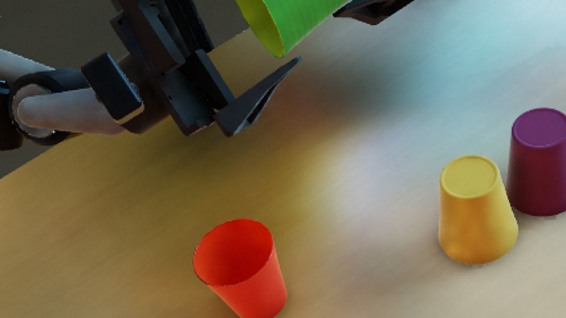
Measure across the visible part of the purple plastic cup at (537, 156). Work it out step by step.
Real size ≈ 10.3 cm
Edge pixels: (527, 110), (550, 215)
Size in pixels = √((550 − 527)² + (215 − 110)²) = 107 px
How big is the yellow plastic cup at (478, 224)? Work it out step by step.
Real size ≈ 10.2 cm
Edge pixels: (478, 155), (478, 263)
Size in pixels = 263 − 155 = 108 px
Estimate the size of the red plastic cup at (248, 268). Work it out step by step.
Real size ≈ 10.0 cm
Edge pixels: (210, 230), (284, 304)
Size in pixels = √((284 − 210)² + (304 − 230)²) = 105 px
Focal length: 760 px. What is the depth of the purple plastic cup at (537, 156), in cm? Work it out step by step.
Depth = focal length × real size ÷ size in pixels = 760 × 10.3 ÷ 107 = 73.2 cm
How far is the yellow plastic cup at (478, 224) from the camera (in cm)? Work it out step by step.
Depth = focal length × real size ÷ size in pixels = 760 × 10.2 ÷ 108 = 71.8 cm
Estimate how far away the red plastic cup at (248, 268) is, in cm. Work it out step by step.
Depth = focal length × real size ÷ size in pixels = 760 × 10.0 ÷ 105 = 72.4 cm
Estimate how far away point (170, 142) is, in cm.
92.7
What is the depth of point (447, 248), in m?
0.727
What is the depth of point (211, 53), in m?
1.015
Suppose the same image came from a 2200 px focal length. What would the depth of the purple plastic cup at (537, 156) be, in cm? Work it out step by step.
Depth = focal length × real size ÷ size in pixels = 2200 × 10.3 ÷ 107 = 211.8 cm
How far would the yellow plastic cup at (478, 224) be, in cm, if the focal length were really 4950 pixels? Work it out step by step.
Depth = focal length × real size ÷ size in pixels = 4950 × 10.2 ÷ 108 = 467.5 cm
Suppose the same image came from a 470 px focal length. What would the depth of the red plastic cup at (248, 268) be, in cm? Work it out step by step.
Depth = focal length × real size ÷ size in pixels = 470 × 10.0 ÷ 105 = 44.8 cm
